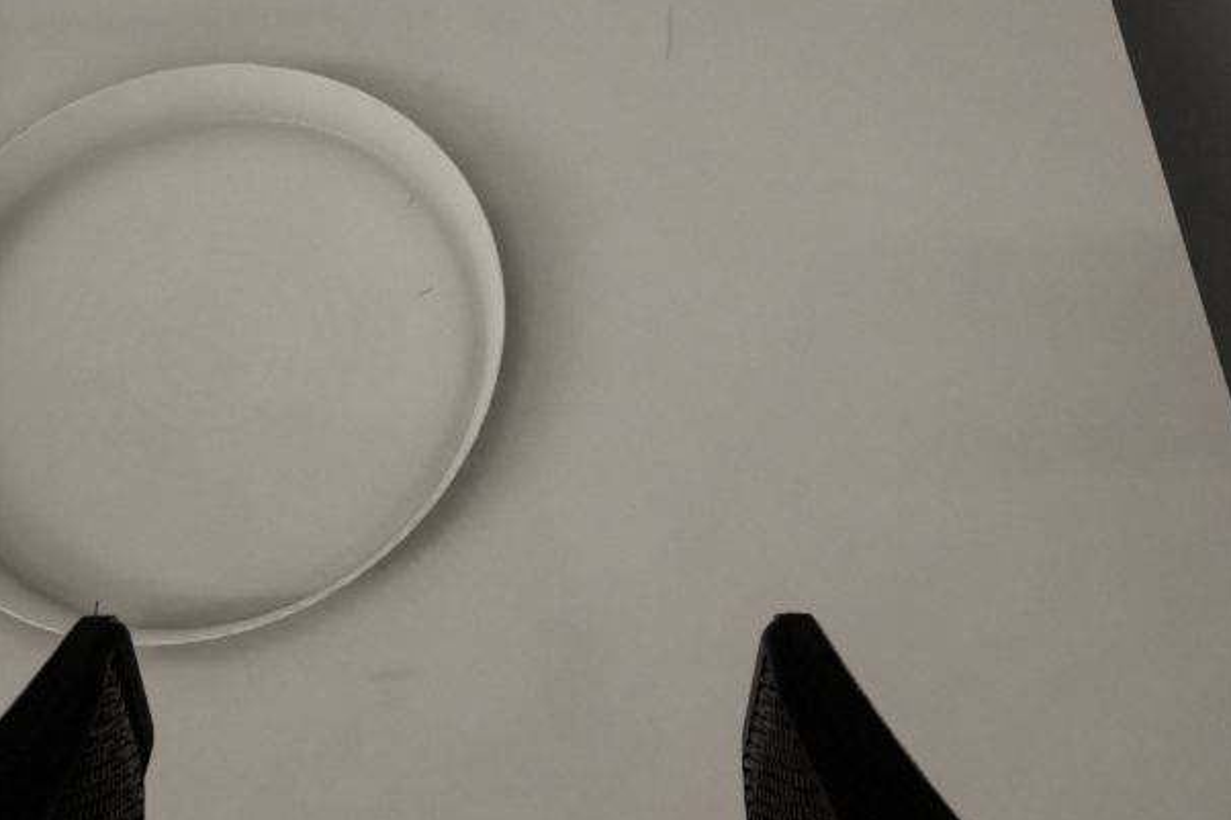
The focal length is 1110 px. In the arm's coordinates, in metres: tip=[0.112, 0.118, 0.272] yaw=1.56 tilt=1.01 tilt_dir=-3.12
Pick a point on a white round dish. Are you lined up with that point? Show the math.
White round dish: at (270, 422)
Spot straight below the gripper: (515, 777)
Gap right in the picture: about -0.071 m
Gap up in the picture: about 0.098 m
Picture right, in the arm's axes = (cos(yaw), sin(yaw)) = (cos(1.56), sin(1.56)) = (0.011, 1.000)
Picture up, in the arm's axes = (-sin(yaw), cos(yaw)) = (-1.000, 0.011)
Move = gap right * picture right + gap up * picture up = -0.071 * (0.011, 1.000) + 0.098 * (-1.000, 0.011) = (-0.099, -0.070) m
Target = tip + move = (0.112, 0.118) + (-0.099, -0.070) = (0.013, 0.048) m
Length of the move = sqrt((-0.099)^2 + (-0.070)^2) = 0.121 m
Lined up (within 0.02 m)? 0.121 >= 0.02, so no
